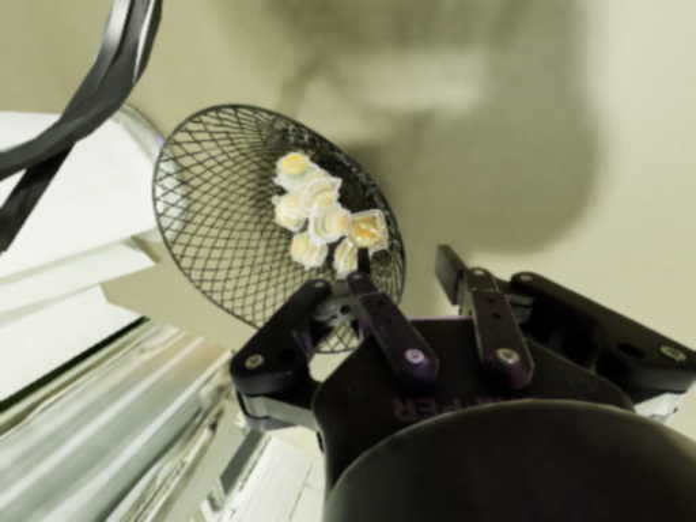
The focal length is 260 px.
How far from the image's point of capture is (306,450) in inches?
20.20

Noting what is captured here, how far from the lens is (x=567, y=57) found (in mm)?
169

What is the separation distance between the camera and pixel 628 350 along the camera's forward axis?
0.077m

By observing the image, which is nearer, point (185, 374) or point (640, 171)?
point (640, 171)

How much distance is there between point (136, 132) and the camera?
29.1 cm

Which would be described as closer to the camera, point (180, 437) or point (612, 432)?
point (612, 432)

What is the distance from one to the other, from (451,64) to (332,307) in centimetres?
20.0

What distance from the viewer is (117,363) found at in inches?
20.34

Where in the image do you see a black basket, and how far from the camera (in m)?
(404, 271), 0.154 m

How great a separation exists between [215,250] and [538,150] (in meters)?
0.370

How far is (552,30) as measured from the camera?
0.166 meters

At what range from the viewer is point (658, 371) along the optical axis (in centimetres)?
7.0

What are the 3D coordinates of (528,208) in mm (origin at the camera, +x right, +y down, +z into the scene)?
(149, -43, 212)

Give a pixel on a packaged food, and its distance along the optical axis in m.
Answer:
[320,233], 0.241 m

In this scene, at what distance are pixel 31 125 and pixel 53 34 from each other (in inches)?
6.29

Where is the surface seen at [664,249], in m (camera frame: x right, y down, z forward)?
(0.241, -0.009, 0.195)

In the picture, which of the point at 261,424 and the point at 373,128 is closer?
the point at 261,424

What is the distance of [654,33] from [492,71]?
0.085 meters

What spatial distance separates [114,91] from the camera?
0.076 m
